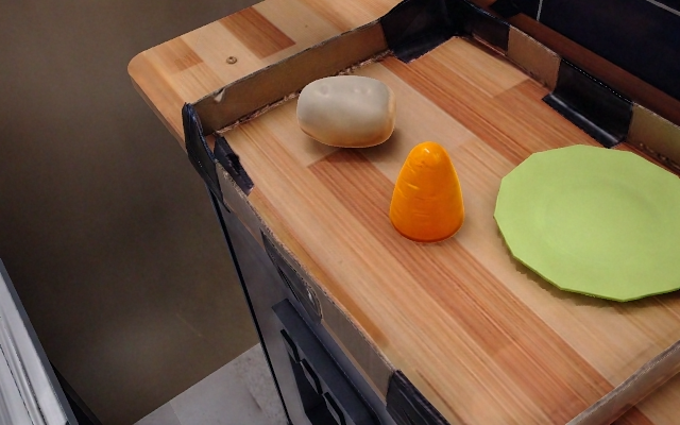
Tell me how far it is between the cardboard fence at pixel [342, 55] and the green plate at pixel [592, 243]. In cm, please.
19.5
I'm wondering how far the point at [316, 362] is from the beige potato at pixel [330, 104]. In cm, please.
16.2
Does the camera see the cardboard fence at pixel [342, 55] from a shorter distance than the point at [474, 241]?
no
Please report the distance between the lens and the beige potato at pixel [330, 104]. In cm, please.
34.1
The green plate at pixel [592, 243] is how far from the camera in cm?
30.7
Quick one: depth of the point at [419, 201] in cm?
30.4
